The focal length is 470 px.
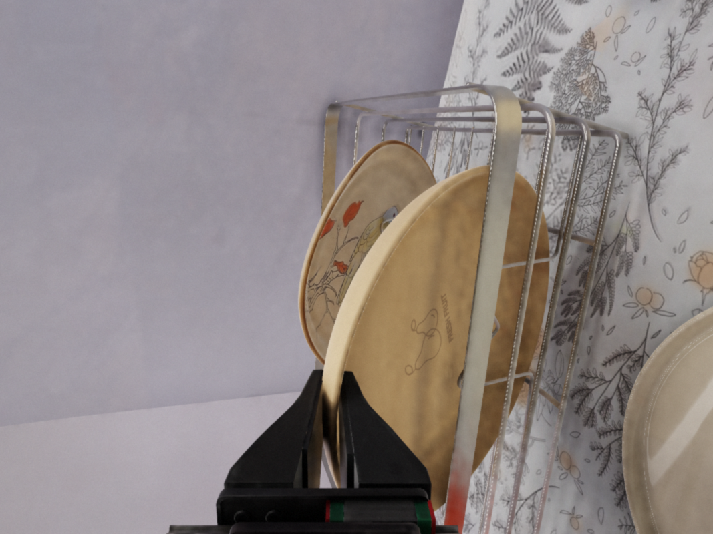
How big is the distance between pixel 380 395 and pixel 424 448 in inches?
2.79

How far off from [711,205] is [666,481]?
0.150m

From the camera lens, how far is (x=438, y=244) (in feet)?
0.837

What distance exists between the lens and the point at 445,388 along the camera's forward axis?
0.301 m

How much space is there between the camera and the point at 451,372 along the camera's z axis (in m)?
0.302

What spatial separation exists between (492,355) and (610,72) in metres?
0.195

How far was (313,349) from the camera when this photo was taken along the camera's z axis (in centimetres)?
33.9

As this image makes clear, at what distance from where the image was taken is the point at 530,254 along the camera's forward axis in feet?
0.816

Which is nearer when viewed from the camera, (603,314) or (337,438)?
(337,438)

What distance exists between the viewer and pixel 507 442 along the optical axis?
409 mm

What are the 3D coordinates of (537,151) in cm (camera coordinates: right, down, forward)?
(13.7, -8.7, 36.1)

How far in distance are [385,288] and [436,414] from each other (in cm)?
11.4

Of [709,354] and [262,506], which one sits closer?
[262,506]

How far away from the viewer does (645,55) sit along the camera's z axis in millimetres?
275

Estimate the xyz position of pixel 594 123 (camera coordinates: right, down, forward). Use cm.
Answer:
(13.6, -8.2, 27.4)

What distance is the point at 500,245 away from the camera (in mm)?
239

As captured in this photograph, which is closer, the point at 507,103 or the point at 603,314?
the point at 507,103
